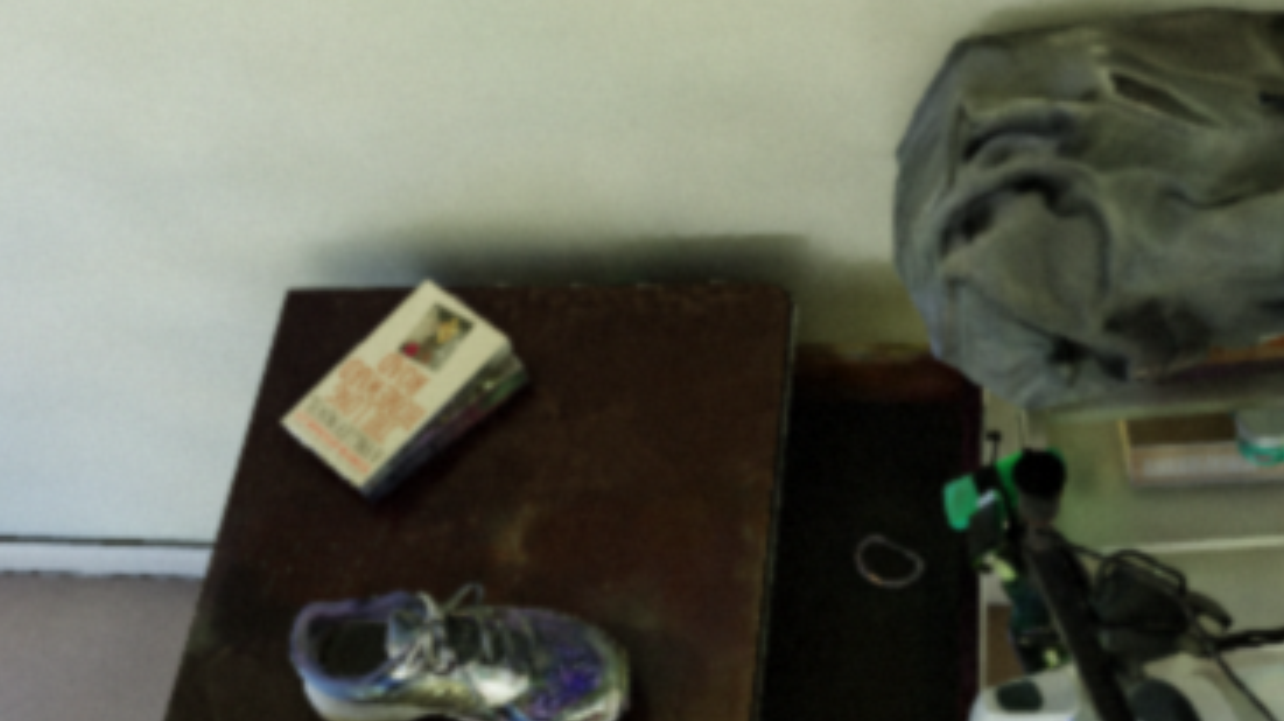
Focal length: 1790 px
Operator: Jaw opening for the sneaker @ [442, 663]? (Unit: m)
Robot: Something like 0.10m.
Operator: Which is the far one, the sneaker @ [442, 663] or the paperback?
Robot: The more distant is the paperback.
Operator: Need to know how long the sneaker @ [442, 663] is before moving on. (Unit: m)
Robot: 0.26m or so.
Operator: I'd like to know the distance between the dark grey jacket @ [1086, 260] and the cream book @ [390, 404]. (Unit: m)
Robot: My estimate is 0.63m.
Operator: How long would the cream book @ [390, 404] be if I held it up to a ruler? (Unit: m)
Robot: My estimate is 0.18m.
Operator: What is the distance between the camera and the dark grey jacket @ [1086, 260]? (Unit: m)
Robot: I'd estimate 1.23m.
